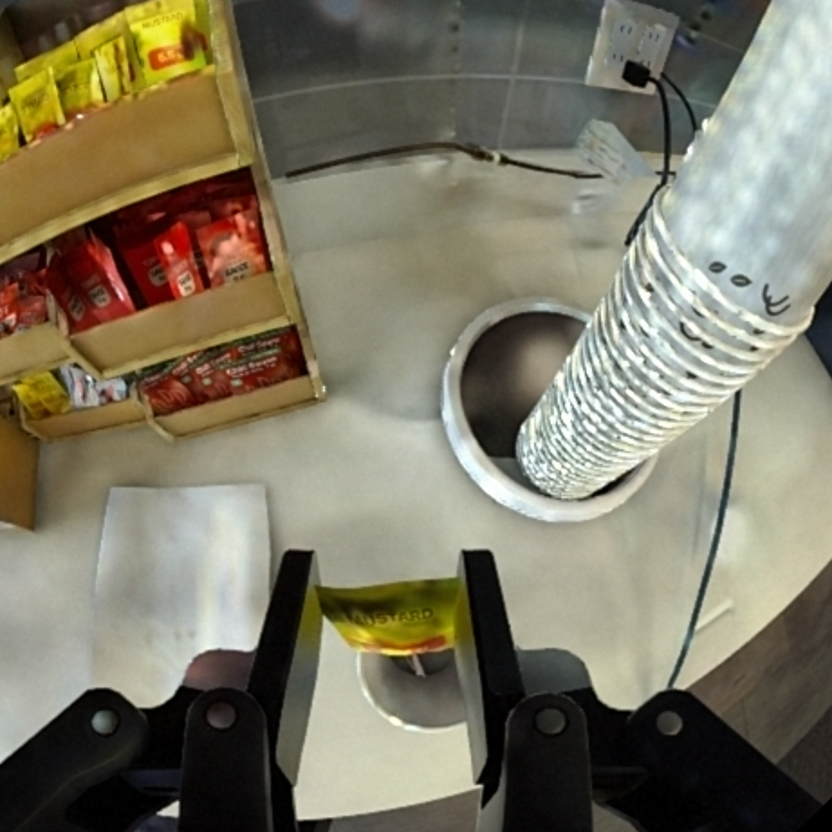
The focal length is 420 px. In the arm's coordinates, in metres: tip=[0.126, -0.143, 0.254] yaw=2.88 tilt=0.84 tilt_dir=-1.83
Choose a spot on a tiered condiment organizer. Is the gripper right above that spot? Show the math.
Tiered condiment organizer: at (18, 201)
Going straight down, the gripper lands at: (390, 586)
Offset right in the image ≈ -0.179 m
Offset up in the image ≈ 0.136 m
Image right, in the arm's axes = (cos(yaw), sin(yaw)) = (cos(2.88), sin(2.88)) = (-0.966, 0.259)
Image up, in the arm's axes = (-sin(yaw), cos(yaw)) = (-0.259, -0.966)
Move = offset right × image right + offset up × image up = -0.179 × (-0.966, 0.259) + 0.136 × (-0.259, -0.966) = (0.138, -0.178) m
Goal = tip + move = (0.126, -0.143) + (0.138, -0.178) = (0.264, -0.321) m
Distance to move = √(0.138² + (-0.178)²) = 0.225 m
Lined up (within 0.02 m)? 0.225 ≥ 0.02, so no
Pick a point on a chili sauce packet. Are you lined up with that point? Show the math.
Chili sauce packet: at (264, 369)
Going straight down, the gripper lands at: (390, 586)
Offset right in the image ≈ -0.108 m
Offset up in the image ≈ 0.172 m
Image right, in the arm's axes = (cos(yaw), sin(yaw)) = (cos(2.88), sin(2.88)) = (-0.966, 0.259)
Image up, in the arm's axes = (-sin(yaw), cos(yaw)) = (-0.259, -0.966)
Move = offset right × image right + offset up × image up = -0.108 × (-0.966, 0.259) + 0.172 × (-0.259, -0.966) = (0.060, -0.194) m
Goal = tip + move = (0.126, -0.143) + (0.060, -0.194) = (0.186, -0.337) m
Distance to move = √(0.060² + (-0.194)²) = 0.203 m
Lined up (within 0.02 m)? 0.203 ≥ 0.02, so no
